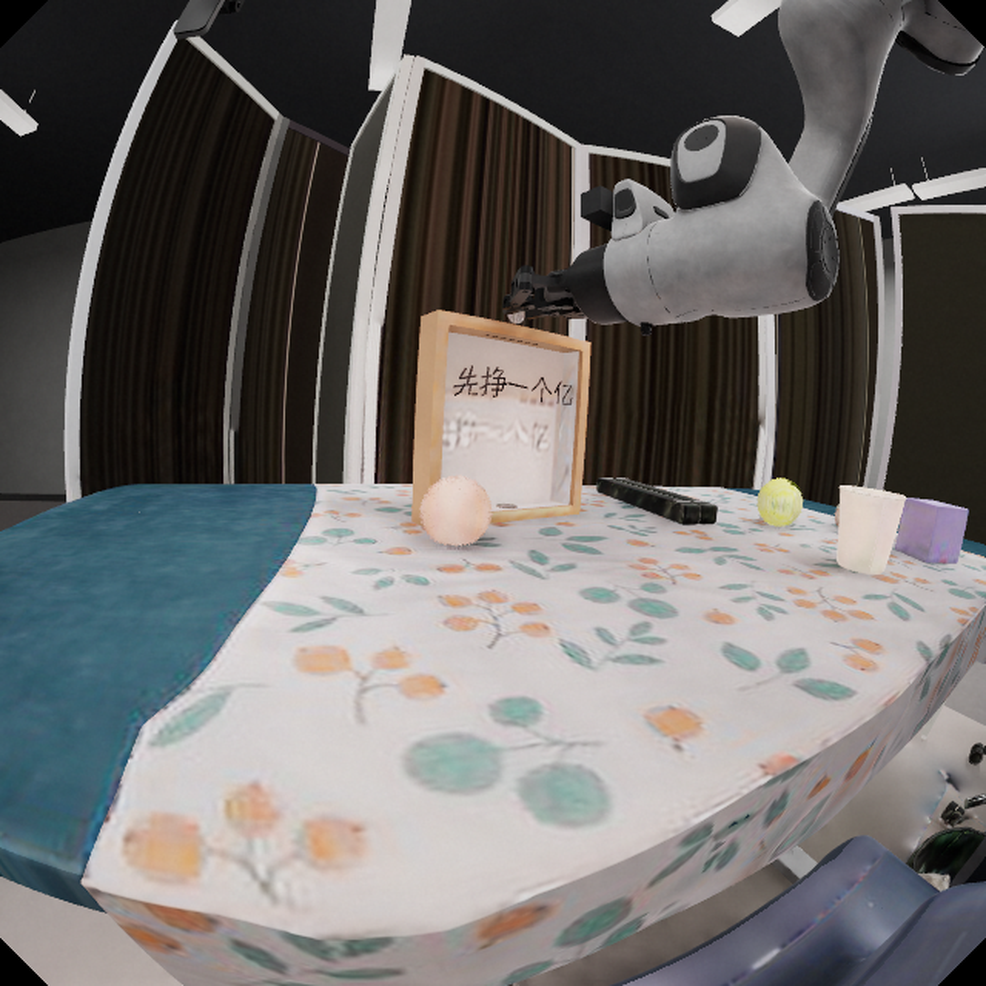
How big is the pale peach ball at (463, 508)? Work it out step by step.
Real span ≈ 6.3 cm
Edges: (422, 519), (491, 501)
Apparent span = √((491 − 422)² + (519 − 501)²) = 71 px
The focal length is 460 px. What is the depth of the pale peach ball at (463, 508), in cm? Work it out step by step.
Depth = focal length × real span ÷ apparent span = 460 × 6.3 ÷ 71 = 40.8 cm
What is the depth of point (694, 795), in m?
0.117
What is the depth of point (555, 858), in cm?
9.6
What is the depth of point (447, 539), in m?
0.401
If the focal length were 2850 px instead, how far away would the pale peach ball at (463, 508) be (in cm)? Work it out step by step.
Depth = focal length × real span ÷ apparent span = 2850 × 6.3 ÷ 71 = 252.9 cm
